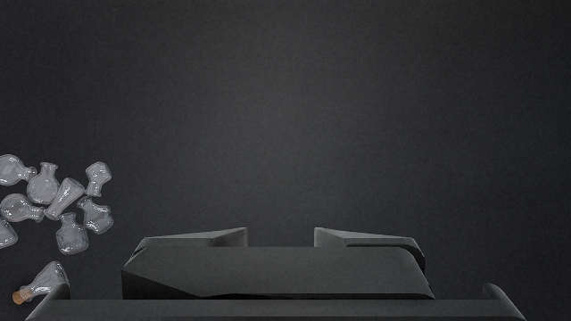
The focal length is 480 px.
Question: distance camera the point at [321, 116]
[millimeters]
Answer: About 314mm

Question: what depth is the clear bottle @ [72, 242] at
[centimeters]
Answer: About 29.0cm

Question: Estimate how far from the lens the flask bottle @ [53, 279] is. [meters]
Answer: About 0.291m

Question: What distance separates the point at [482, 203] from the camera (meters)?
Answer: About 0.300m

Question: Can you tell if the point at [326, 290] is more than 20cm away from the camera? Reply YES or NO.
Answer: NO

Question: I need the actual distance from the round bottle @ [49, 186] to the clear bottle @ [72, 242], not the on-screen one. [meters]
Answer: About 0.040m

